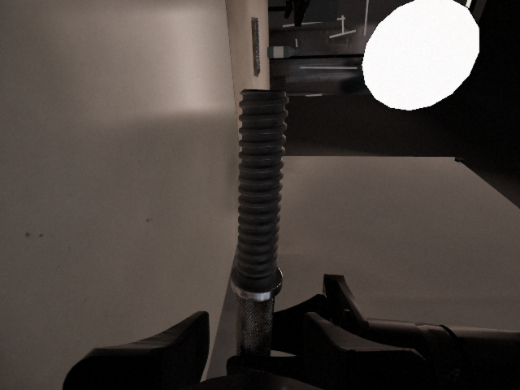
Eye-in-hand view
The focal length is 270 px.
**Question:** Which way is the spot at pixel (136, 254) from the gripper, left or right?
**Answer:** Left

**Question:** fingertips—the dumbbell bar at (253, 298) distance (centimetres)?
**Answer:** 2.1 cm

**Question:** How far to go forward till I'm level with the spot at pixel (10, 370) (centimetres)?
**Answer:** 2.6 cm

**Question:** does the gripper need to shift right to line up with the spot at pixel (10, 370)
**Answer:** Nope

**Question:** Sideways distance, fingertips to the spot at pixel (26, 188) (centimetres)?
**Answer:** 14.9 cm left

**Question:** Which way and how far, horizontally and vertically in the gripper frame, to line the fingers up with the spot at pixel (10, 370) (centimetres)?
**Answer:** 15.3 cm left, then 3.5 cm down

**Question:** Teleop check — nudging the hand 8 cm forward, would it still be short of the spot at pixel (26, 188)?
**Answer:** Nope

